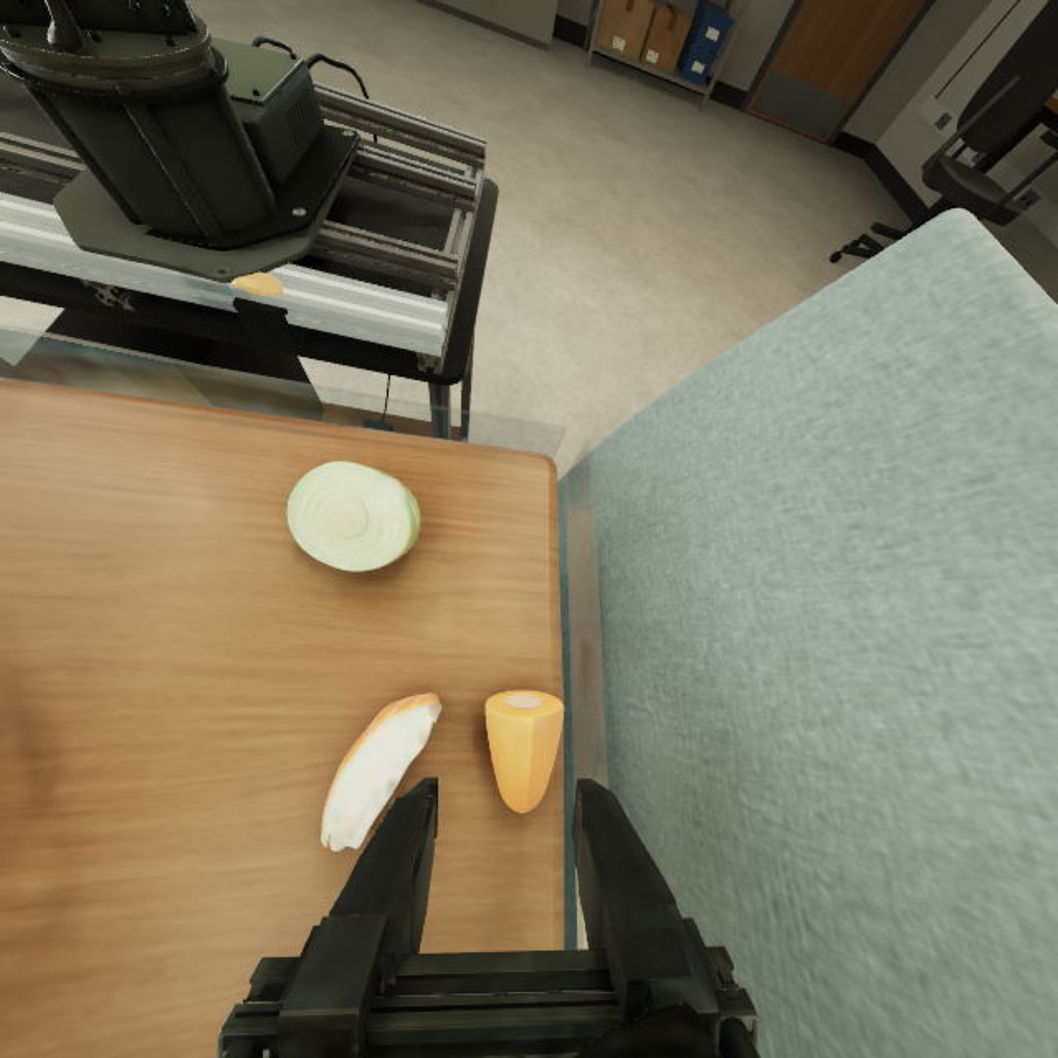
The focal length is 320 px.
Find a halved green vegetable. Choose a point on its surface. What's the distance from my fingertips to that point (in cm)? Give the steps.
Where the fingertips would meet: pixel (508, 799), depth ≈ 10.7 cm
Halved green vegetable: pixel (341, 518), depth ≈ 15.0 cm
Forward = object depth - fingertip depth = 15.0 - 10.7 = 4.3 cm
Right of the fingertips ≈ -8.0 cm
Down from the fingertips ≈ -9.5 cm
Total distance = √(forward² + right² + down²) = √(4.3² + (-8.0)² + (-9.5)²) = 13.1 cm
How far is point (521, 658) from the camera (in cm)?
17.5
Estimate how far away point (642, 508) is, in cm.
24.5
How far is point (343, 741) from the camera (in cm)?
14.6
